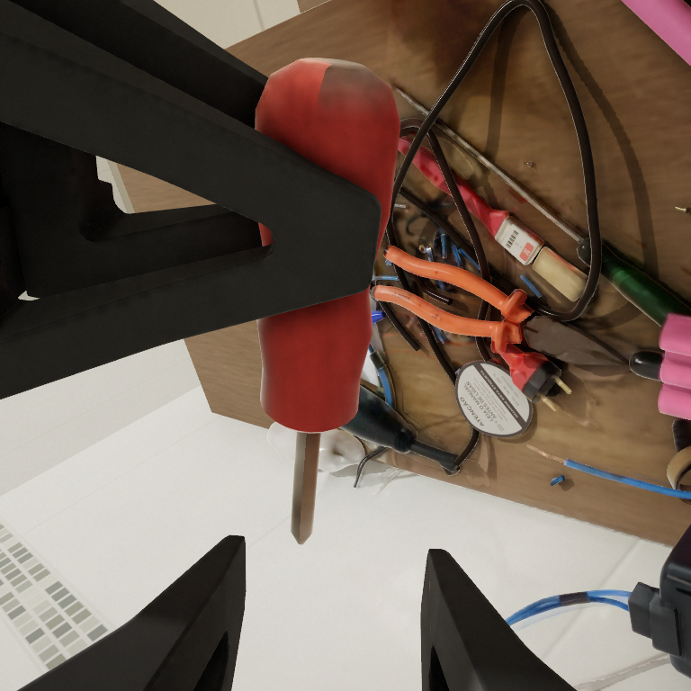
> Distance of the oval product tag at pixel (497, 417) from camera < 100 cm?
yes
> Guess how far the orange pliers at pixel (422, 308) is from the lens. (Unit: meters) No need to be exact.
0.57 m
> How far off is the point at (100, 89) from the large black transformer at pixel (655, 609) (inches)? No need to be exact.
16 in
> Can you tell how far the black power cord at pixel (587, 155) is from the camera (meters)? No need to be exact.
0.42 m
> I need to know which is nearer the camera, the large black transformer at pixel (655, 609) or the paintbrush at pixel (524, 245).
the large black transformer
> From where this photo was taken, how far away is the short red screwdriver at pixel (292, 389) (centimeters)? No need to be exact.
12 cm
